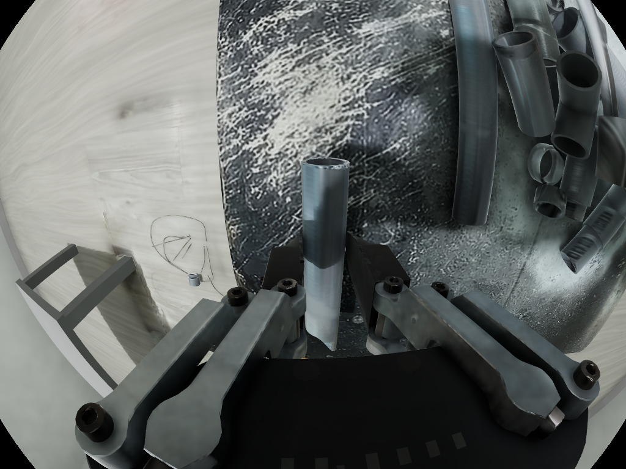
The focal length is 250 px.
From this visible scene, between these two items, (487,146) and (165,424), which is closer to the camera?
(165,424)

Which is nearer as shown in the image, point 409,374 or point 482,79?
point 409,374

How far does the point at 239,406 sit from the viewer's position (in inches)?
1.28

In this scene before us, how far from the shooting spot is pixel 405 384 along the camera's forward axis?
0.036 metres

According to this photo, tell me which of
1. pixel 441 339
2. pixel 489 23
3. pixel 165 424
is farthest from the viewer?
pixel 489 23

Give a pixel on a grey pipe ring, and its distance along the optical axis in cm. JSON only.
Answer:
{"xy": [554, 197], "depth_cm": 9.8}

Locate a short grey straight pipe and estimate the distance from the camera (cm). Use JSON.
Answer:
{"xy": [532, 116], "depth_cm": 8.3}

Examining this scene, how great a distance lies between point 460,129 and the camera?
0.107m

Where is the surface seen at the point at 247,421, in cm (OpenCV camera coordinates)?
(-1.0, 2.9, 3.0)

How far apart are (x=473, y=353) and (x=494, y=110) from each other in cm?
11.6

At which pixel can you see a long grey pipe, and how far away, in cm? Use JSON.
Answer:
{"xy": [319, 204], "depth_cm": 10.5}

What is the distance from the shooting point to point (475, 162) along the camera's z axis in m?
0.105

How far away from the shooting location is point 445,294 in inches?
2.34

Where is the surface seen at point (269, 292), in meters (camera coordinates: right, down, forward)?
(-0.010, 0.013, 0.054)

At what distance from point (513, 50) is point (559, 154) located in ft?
0.258

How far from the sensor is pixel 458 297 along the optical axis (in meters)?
0.051

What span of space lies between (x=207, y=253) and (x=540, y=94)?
1.911 ft

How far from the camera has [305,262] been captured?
0.124m

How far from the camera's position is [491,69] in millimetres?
80
